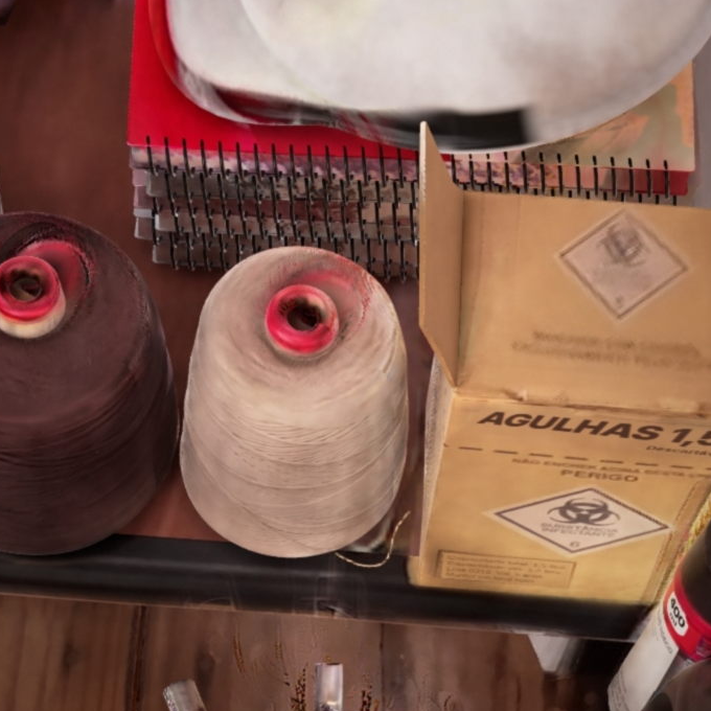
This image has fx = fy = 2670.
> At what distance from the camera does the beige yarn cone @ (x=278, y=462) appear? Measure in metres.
1.25 m or so.
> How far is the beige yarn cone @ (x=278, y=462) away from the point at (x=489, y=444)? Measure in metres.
Looks like 0.11 m.
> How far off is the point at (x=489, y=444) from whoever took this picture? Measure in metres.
Maybe 1.19 m.
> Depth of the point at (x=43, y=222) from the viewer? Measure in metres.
Roughly 1.26 m.
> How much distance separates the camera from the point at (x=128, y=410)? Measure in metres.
I'd estimate 1.25 m.
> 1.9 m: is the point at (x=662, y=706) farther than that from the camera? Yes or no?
No
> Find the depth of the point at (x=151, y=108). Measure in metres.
It's roughly 1.30 m from the lens.
